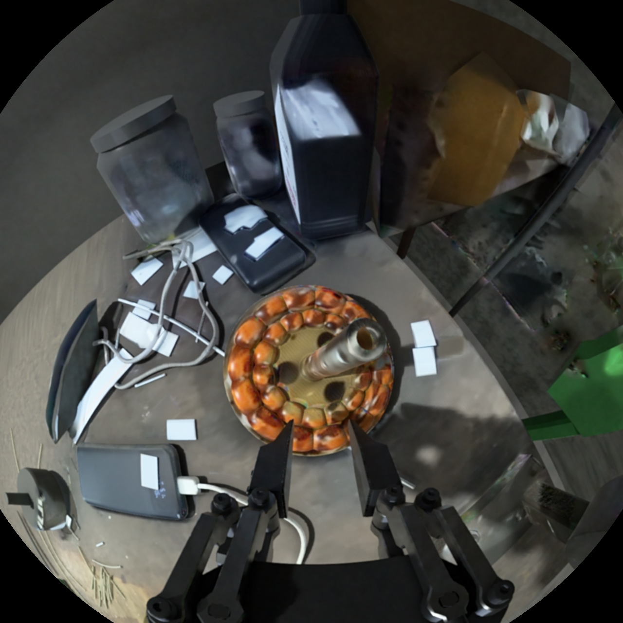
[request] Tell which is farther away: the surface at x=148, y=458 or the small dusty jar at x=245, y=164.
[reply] The small dusty jar at x=245, y=164.
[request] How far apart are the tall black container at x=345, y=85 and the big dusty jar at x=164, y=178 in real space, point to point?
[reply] 0.197 m.
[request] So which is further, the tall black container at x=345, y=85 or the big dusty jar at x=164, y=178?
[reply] The big dusty jar.
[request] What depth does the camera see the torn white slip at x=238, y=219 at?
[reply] 0.274 m.
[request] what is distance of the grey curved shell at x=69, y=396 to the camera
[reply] 0.172 m.
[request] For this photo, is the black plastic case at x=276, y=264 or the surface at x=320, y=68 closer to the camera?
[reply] The surface at x=320, y=68.
